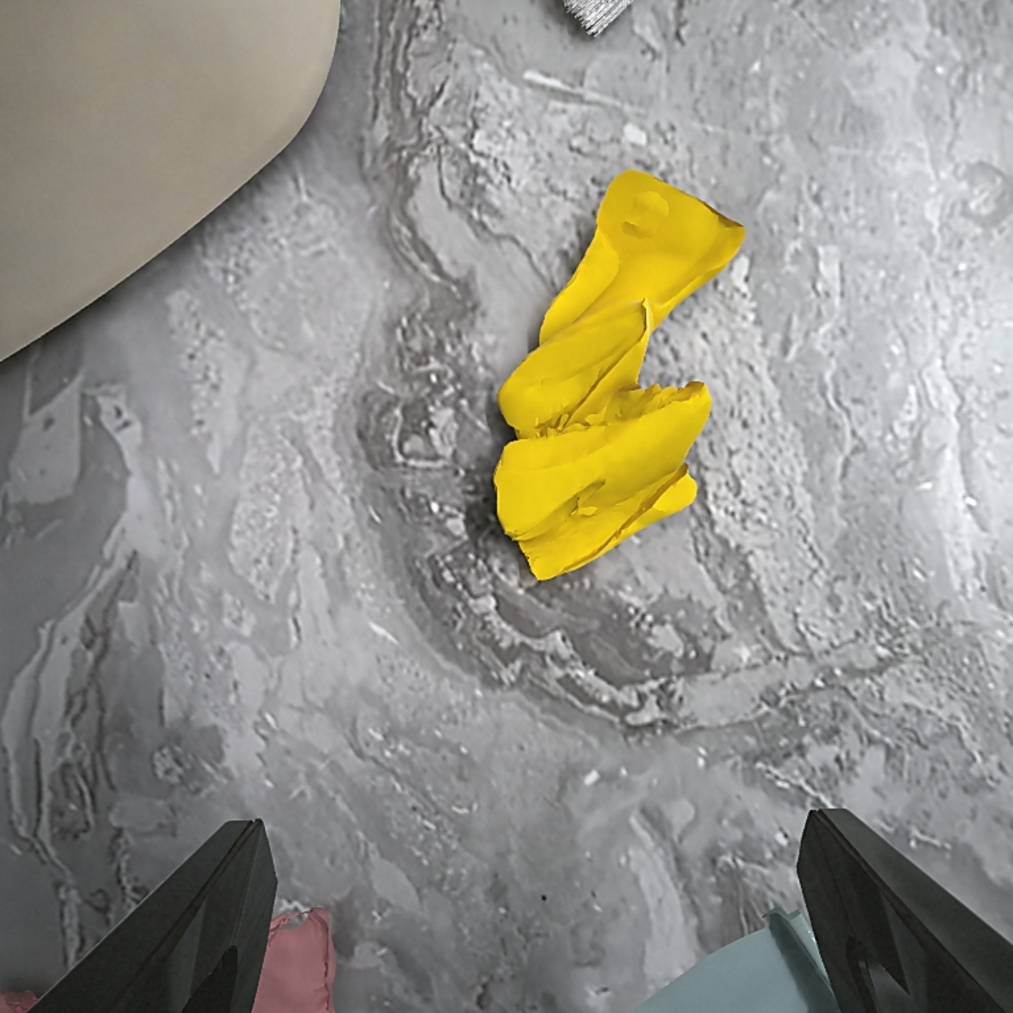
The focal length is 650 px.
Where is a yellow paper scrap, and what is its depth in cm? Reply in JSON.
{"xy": [571, 451], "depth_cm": 13.8}
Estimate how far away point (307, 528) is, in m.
0.16
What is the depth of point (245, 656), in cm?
16.3
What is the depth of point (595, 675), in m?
0.15
